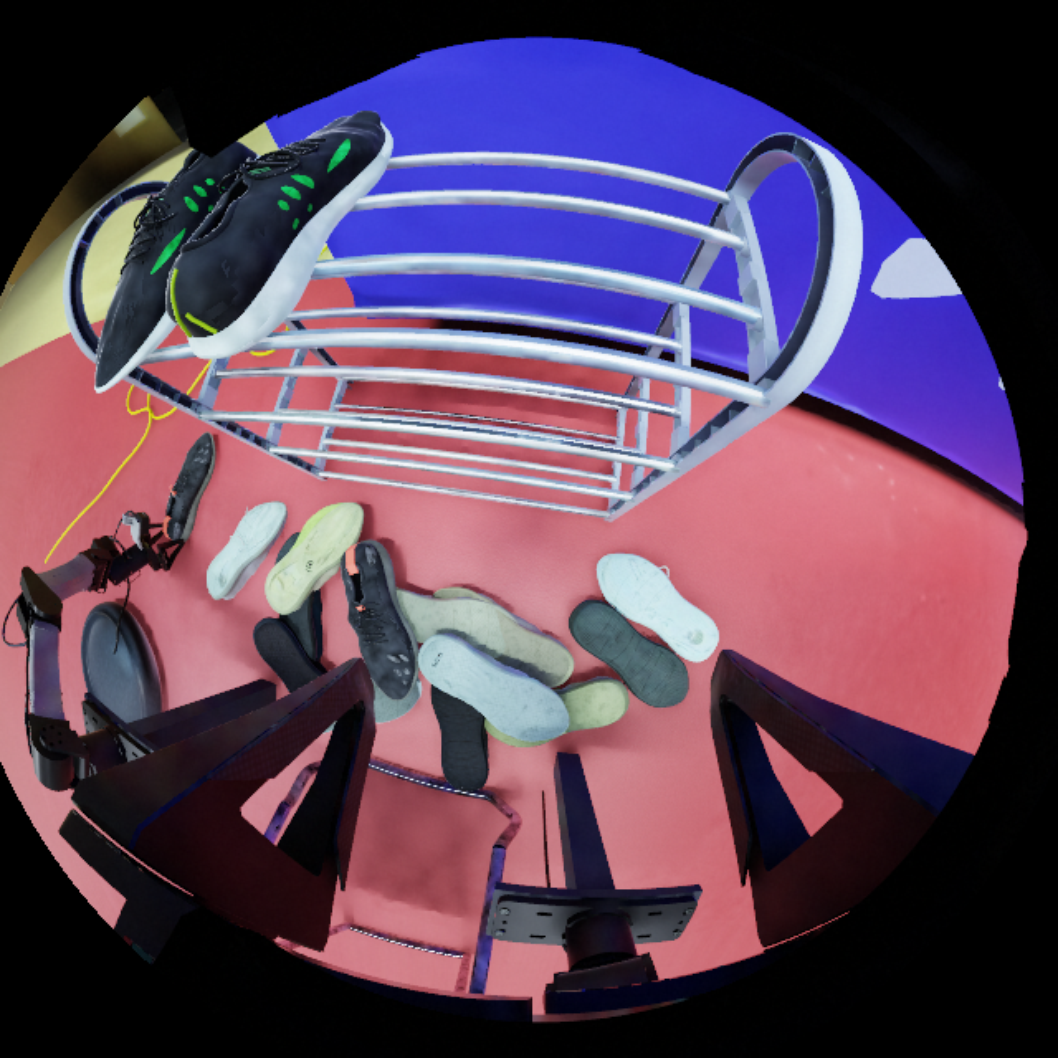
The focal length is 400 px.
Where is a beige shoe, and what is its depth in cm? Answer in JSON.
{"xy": [481, 629], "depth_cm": 64.3}
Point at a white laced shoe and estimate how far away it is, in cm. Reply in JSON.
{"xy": [648, 584], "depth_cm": 65.7}
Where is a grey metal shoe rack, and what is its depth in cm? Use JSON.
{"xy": [820, 318], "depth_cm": 13.4}
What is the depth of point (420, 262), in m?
0.204
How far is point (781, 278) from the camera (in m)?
0.382
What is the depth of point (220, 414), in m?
0.360
